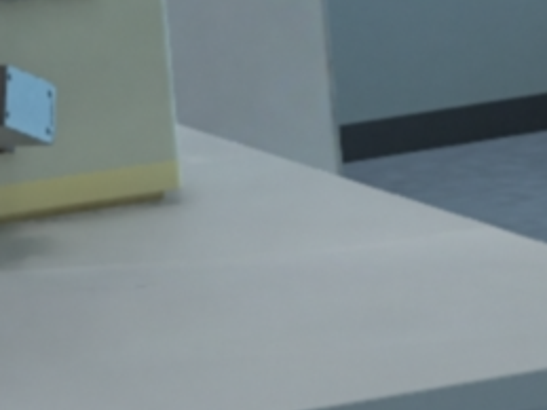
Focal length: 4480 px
Between the point at [250, 396] and the point at [180, 201], which is further from where the shot was taken? the point at [180, 201]
Estimate depth: the point at [284, 58]. about 4.43 m
Between the point at [313, 353] and the point at [180, 45], which is nearer the lens? the point at [313, 353]
Tell me how far into the scene the point at [203, 392] sits, measured from the camera. about 2.68 m
